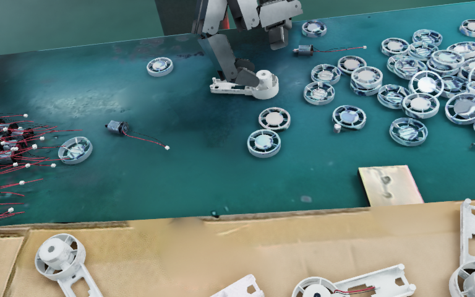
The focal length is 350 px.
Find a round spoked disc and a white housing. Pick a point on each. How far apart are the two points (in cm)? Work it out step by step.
Round spoked disc: at (350, 116), depth ≈ 42.4 cm
White housing: at (52, 249), depth ≈ 31.8 cm
Gap in the image plane ≈ 33.1 cm
Depth gap = 42.4 − 31.8 = 10.6 cm
Distance = √(gap in the image plane² + depth gap²) = √(33.1² + 10.6²) = 34.8 cm
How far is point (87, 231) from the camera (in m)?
0.34
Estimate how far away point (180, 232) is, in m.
0.33
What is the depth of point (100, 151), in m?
0.43
